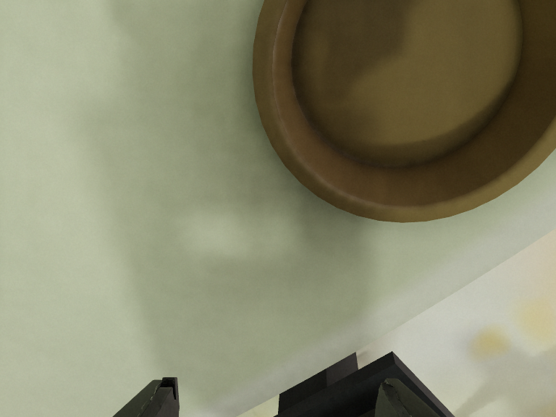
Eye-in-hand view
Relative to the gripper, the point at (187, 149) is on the left.
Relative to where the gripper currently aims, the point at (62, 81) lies 3.2 inches left and 2.2 inches up.
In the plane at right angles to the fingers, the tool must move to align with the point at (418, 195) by 1.9 inches right and 0.8 inches up.
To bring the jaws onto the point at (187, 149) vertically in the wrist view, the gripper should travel 1.2 inches up.
